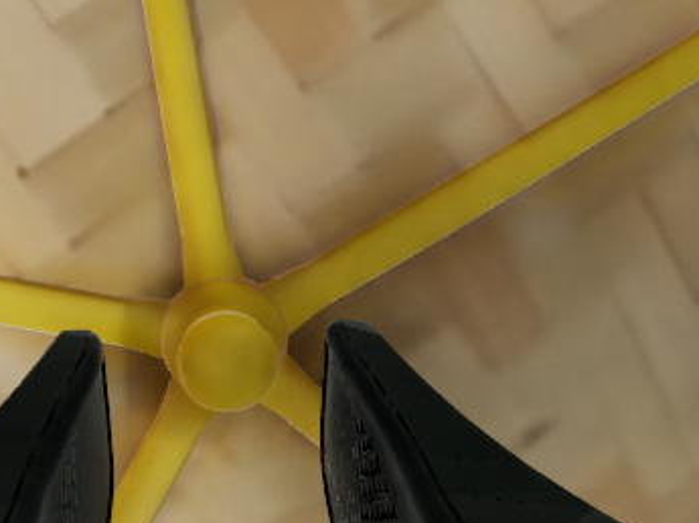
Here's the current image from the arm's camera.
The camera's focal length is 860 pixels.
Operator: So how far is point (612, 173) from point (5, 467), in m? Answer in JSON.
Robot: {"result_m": 0.102}
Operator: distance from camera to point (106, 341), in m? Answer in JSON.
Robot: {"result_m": 0.124}
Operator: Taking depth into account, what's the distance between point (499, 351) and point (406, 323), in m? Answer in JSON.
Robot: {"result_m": 0.017}
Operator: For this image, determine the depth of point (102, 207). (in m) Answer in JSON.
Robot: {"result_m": 0.122}
